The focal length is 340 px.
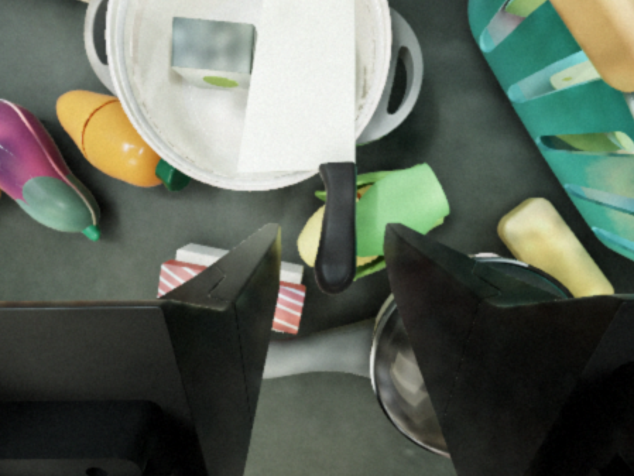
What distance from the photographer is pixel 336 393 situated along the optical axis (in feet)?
0.745

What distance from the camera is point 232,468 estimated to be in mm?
64

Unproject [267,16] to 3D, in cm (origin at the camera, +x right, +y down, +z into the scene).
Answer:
(-2.2, -9.8, 15.0)

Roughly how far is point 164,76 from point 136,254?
0.350 feet

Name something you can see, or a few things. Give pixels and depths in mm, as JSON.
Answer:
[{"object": "grey block", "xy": [202, 41], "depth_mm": 155}, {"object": "toy cleaver", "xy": [295, 44], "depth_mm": 147}, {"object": "purple toy eggplant", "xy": [0, 123], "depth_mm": 167}]

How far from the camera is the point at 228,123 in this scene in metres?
0.197

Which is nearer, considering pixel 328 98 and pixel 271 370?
pixel 328 98

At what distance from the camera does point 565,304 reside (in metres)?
0.044

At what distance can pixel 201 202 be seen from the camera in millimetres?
207

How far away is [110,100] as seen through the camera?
0.169m

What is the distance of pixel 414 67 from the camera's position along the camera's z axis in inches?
5.91

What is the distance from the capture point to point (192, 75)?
16.9 centimetres

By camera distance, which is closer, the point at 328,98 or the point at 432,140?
the point at 328,98

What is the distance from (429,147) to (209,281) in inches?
6.79

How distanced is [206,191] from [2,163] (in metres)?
0.100

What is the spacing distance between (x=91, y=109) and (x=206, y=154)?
0.058 m

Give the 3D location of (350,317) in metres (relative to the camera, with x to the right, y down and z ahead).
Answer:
(0.021, 0.050, 0.219)

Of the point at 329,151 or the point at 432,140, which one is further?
the point at 432,140
